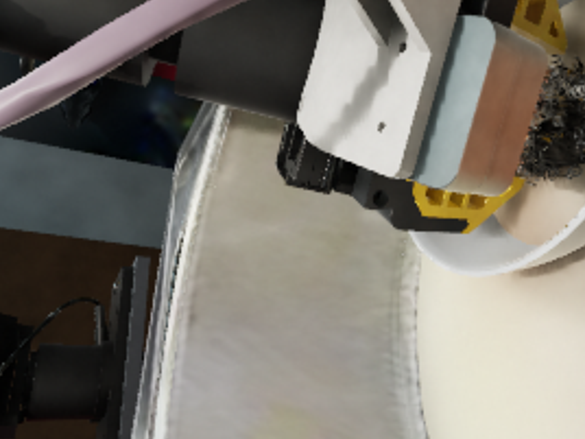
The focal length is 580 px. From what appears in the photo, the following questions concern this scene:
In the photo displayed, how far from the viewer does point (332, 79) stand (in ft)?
0.522

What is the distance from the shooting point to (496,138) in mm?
134

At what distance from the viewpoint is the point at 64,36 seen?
18.4cm

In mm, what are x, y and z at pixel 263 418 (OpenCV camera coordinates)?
(-12, 91, 278)

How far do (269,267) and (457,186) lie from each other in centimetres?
18.3

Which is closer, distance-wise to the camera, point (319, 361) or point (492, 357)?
point (492, 357)

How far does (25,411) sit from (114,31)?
479 millimetres

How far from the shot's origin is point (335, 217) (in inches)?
12.32

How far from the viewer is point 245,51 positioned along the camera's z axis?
187 millimetres

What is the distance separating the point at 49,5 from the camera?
17.8 centimetres

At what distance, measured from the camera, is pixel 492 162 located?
0.136 metres

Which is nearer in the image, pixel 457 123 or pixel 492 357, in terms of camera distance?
pixel 457 123

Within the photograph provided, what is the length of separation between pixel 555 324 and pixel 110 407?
1.335ft

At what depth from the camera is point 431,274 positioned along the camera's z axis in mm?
299

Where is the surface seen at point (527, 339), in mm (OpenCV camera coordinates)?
(93, 47, 223)

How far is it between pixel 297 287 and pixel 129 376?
27.5 cm

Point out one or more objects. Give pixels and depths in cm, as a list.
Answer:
- grey steel wool scrubber (575,140): 20.6 cm
